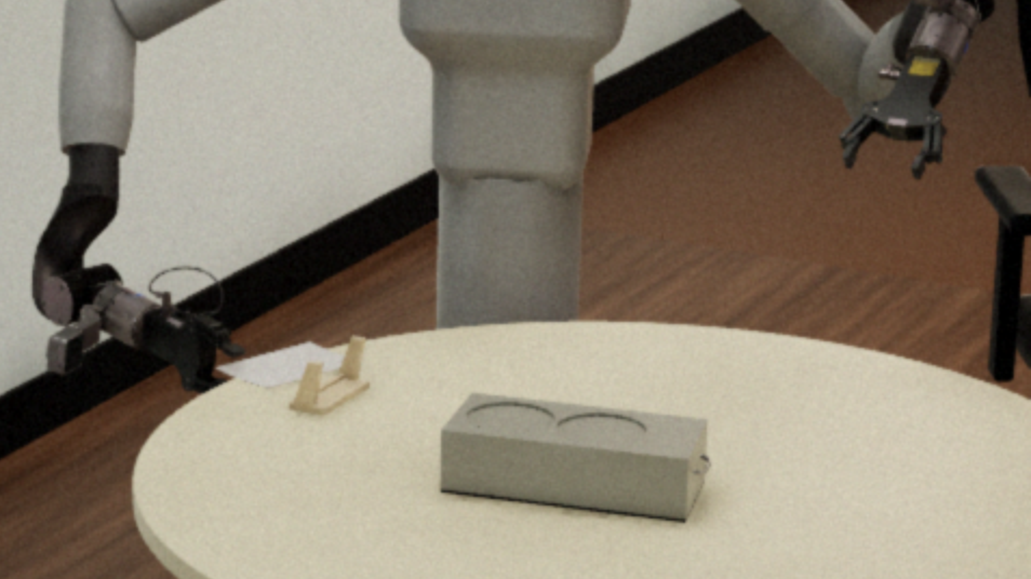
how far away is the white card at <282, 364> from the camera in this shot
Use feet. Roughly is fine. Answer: 13ft
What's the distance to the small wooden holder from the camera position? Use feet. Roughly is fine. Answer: 13ft
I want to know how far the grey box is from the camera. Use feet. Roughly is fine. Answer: 12ft
